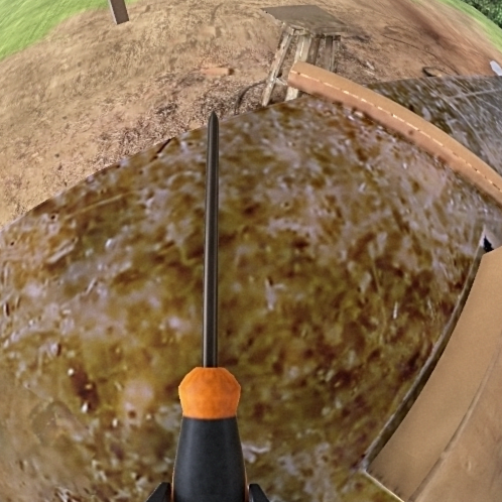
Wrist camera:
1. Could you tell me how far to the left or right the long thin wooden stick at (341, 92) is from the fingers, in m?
Best guess: 0.083 metres right.
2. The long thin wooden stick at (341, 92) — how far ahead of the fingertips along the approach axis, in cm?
10.0 centimetres in the pointing direction.
